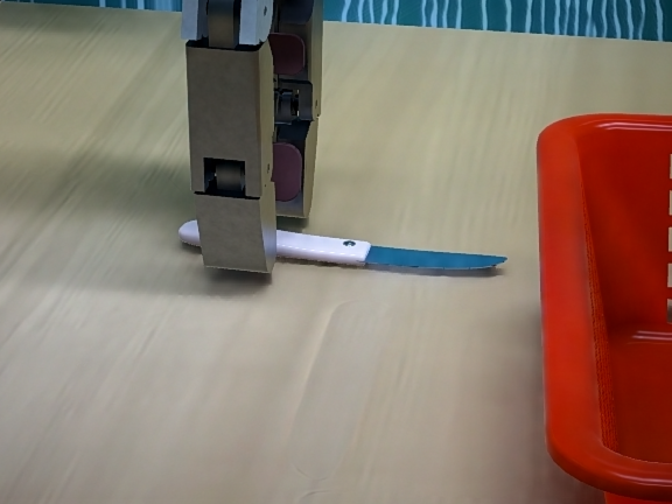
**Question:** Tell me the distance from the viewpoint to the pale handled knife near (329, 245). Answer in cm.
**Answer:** 107 cm

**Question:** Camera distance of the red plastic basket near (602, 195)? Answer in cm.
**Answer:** 97 cm

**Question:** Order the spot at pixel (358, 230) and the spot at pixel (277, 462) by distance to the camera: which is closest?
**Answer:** the spot at pixel (277, 462)

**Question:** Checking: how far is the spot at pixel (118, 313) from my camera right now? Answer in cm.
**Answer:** 101 cm

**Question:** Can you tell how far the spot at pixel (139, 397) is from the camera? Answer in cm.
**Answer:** 93 cm

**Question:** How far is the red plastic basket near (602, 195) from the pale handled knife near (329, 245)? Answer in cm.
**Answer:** 16 cm

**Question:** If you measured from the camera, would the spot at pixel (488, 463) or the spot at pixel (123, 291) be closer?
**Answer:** the spot at pixel (488, 463)

